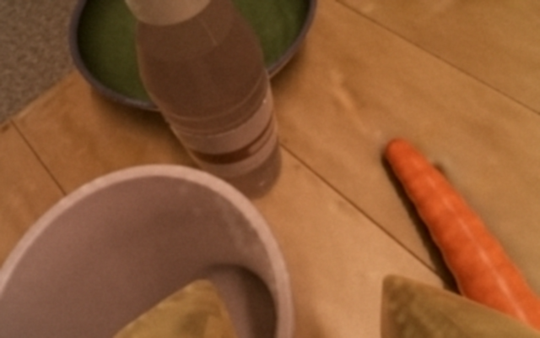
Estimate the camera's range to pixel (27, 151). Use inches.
11.7 inches
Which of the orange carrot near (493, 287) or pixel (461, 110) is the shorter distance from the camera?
the orange carrot near (493, 287)
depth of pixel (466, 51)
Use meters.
0.288 meters
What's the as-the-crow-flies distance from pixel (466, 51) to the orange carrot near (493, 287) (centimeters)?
20.1 centimeters
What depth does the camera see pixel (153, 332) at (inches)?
2.1 inches
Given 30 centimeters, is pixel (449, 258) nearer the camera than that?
yes
